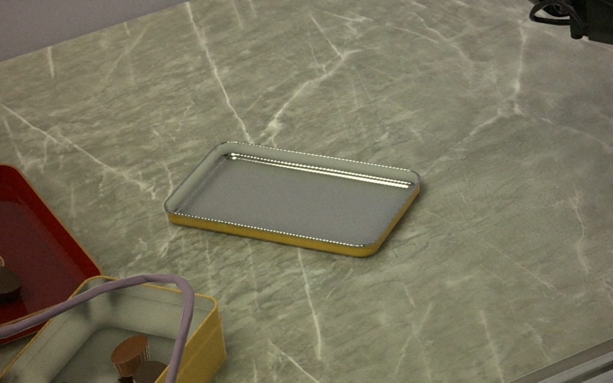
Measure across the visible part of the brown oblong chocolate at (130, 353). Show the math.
True span ≈ 3.5 cm
Opposite edges: (115, 369), (147, 338)
Span in pixels = √((147 - 115)² + (369 - 338)²) = 45 px
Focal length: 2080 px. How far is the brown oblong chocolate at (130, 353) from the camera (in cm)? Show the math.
Depth = focal length × true span / span in pixels = 2080 × 3.5 / 45 = 161.8 cm
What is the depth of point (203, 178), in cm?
179.2
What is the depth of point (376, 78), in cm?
191.6
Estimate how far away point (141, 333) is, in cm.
160.6
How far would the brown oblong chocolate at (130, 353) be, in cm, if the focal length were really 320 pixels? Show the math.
Depth = focal length × true span / span in pixels = 320 × 3.5 / 45 = 24.9 cm
